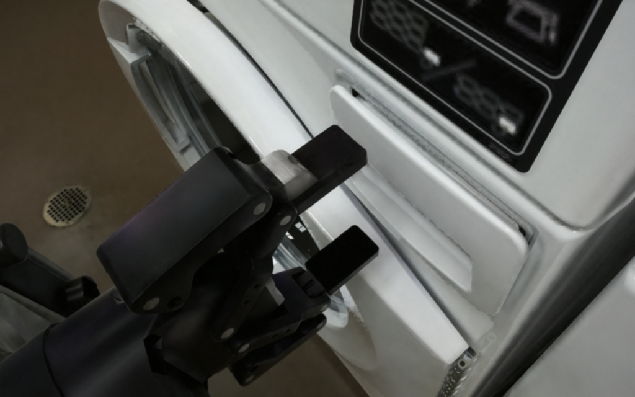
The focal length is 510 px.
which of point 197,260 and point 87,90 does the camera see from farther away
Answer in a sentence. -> Point 87,90 is the more distant one.
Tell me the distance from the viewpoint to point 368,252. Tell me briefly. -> Somewhere near 27.9 cm.
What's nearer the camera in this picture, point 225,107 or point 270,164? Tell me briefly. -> Point 270,164, by the look of it.
